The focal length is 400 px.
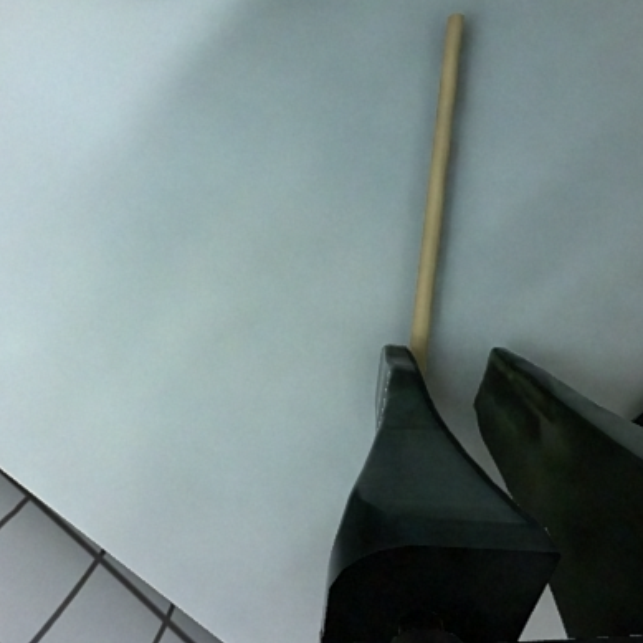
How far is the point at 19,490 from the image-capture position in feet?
0.549

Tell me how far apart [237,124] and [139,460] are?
11.1 centimetres

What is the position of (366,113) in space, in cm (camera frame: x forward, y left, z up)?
(11.5, -1.3, 6.1)

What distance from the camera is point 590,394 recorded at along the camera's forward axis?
13.8 cm

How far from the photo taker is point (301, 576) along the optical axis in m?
0.144

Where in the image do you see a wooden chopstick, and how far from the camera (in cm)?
(423,300), 12.2 cm

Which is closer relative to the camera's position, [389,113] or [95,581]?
[389,113]

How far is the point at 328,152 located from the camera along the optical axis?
117mm

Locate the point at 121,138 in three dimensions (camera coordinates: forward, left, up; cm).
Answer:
(11.1, 5.9, 5.4)

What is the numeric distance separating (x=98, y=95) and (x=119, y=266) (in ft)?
0.165

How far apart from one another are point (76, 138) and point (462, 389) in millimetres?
141

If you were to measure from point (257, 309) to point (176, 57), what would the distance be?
77 mm

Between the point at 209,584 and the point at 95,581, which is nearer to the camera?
the point at 209,584

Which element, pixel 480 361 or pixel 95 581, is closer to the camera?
pixel 480 361

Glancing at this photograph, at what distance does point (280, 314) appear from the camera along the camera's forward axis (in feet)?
0.412

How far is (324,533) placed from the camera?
0.465ft

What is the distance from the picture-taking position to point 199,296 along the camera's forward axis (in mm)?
123

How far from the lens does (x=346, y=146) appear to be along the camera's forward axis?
11.7cm
